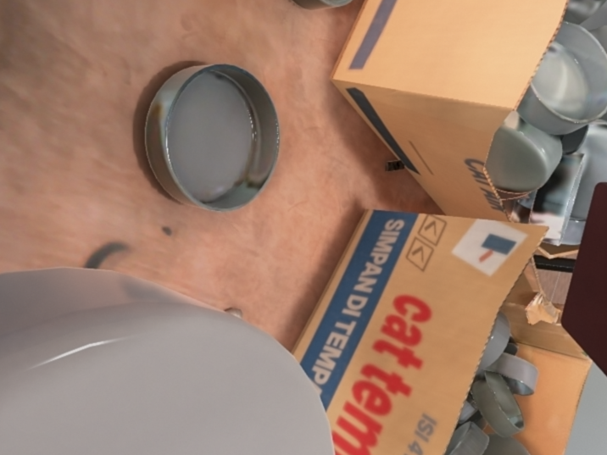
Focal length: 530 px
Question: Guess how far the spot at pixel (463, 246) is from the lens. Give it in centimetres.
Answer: The camera is 53.8 centimetres from the spot at pixel (463, 246).

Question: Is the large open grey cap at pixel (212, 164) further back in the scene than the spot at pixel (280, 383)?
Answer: yes

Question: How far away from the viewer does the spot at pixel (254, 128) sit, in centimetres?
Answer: Roughly 48.5 centimetres.

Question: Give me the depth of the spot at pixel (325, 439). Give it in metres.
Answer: Somewhere near 0.117 metres.

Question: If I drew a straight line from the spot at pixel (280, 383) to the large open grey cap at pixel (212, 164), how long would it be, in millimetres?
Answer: Around 372 millimetres, point to point.

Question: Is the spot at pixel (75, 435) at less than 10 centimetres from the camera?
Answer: yes

